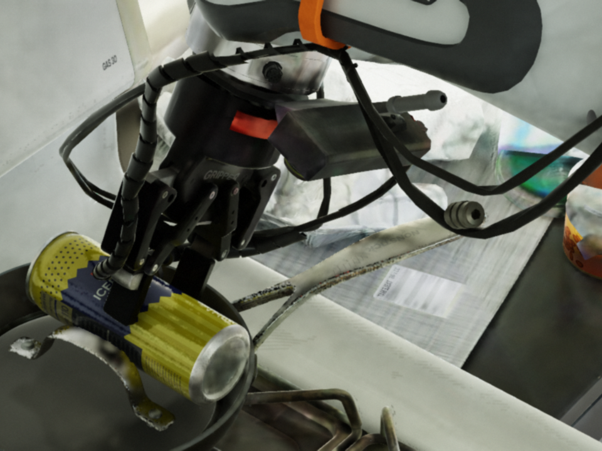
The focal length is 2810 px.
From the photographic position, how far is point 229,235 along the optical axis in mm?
1774

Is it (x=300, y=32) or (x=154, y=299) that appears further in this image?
(x=154, y=299)

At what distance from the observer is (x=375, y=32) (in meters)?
1.464

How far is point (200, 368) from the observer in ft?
5.650

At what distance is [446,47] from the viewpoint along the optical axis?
4.701ft

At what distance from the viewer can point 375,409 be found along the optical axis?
184.9 centimetres

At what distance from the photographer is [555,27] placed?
1410mm

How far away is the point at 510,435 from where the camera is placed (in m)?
1.822

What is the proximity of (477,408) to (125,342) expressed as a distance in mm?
245

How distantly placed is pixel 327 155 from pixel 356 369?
285 mm

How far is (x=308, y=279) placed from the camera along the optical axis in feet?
5.901

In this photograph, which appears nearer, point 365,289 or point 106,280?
point 106,280

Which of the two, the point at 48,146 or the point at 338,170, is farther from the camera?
the point at 48,146

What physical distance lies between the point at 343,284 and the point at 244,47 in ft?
1.825

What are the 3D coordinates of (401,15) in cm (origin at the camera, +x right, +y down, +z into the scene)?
(5.2, -10.8, 145.3)

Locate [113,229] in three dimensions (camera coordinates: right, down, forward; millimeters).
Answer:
(-113, 2, 1696)

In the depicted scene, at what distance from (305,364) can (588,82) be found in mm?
526

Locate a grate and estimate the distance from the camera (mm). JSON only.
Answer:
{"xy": [294, 391], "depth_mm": 1804}
